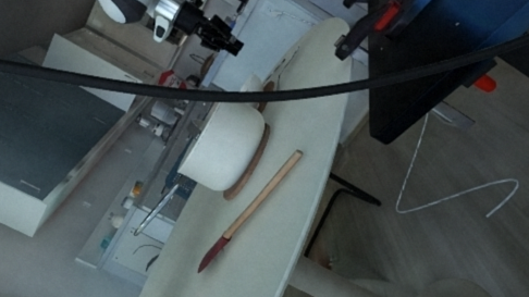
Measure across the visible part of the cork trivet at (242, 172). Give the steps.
Physical size ≈ 16.9 cm
Edges: (226, 199), (269, 129)
Size in pixels = √((269 - 226)² + (199 - 129)²) = 82 px
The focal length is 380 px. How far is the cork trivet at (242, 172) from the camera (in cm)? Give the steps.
Distance = focal length × physical size / size in pixels = 380 × 16.9 / 82 = 78.3 cm
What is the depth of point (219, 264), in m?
0.620
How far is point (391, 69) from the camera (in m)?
0.448
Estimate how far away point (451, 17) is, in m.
0.383
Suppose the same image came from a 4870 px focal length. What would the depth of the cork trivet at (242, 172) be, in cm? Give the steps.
Distance = focal length × physical size / size in pixels = 4870 × 16.9 / 82 = 1003.7 cm
